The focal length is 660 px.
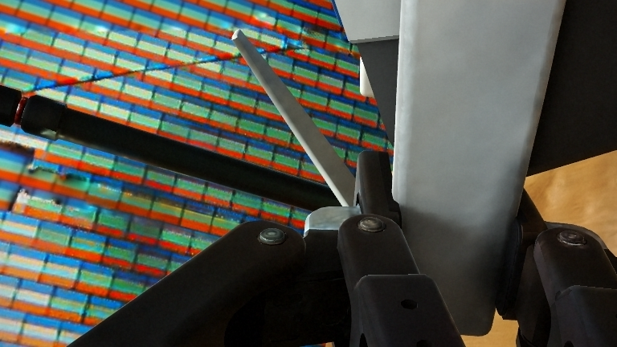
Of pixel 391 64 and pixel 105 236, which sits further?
pixel 105 236

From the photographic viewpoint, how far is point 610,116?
0.13 metres

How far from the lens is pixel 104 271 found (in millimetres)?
869

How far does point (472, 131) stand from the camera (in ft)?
0.41

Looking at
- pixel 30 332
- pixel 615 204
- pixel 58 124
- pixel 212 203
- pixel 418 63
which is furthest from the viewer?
pixel 212 203

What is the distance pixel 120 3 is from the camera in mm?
1008

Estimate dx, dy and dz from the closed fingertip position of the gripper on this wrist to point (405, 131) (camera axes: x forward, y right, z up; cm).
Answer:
(-3.9, -1.3, 1.2)

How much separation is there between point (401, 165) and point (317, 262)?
0.03 metres

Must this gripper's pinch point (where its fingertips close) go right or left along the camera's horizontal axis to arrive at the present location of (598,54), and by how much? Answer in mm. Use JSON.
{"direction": "right", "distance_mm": 24}

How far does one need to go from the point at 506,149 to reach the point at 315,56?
3.189ft

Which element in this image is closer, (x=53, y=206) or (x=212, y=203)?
(x=53, y=206)

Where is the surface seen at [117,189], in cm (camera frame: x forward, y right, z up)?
(91.0, -26.5, -2.3)

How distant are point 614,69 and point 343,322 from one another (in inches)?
2.83

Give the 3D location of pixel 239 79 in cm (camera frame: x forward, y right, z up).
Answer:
(102.4, -10.8, 14.6)

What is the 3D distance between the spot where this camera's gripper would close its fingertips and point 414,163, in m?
0.04

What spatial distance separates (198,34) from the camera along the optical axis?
3.377ft

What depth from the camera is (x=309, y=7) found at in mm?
1109

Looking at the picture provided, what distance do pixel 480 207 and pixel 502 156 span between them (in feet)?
0.04

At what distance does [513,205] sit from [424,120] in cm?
2.6

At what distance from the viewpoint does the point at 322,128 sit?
3.408ft

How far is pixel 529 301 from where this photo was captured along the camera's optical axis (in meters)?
0.13

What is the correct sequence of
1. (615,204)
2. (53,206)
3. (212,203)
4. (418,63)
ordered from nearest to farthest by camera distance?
(418,63)
(615,204)
(53,206)
(212,203)

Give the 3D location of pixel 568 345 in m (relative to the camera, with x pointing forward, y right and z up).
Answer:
(0.100, 0.040, -0.026)

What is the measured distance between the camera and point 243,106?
1.01m

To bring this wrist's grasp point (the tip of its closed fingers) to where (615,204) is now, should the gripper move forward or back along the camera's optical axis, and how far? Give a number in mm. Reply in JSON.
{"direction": "forward", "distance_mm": 178}

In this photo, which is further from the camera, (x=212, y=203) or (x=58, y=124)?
(x=212, y=203)
